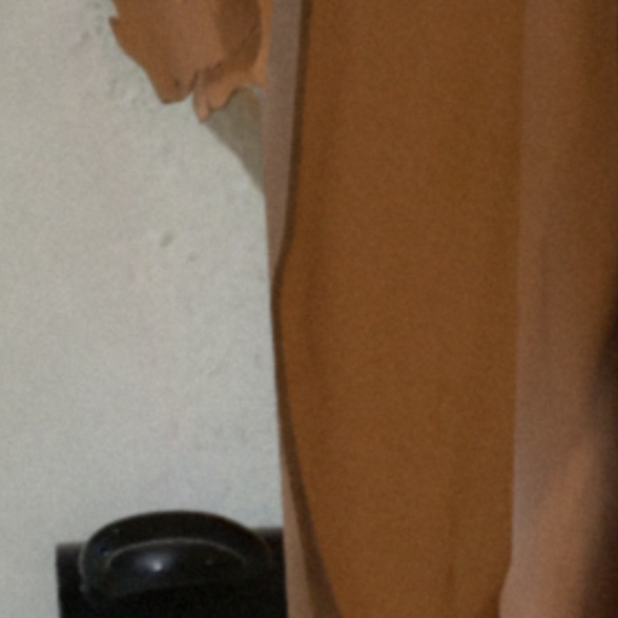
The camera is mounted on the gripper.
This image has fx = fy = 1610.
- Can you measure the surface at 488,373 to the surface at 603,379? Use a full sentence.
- The surface at 488,373 and the surface at 603,379 are 0.048m apart.
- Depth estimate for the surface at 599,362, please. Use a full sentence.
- Relative to the camera, the surface at 599,362 sits at a depth of 0.301m.
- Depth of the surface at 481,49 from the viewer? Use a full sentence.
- The surface at 481,49 is at a depth of 0.321m.
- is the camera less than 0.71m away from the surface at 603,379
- yep
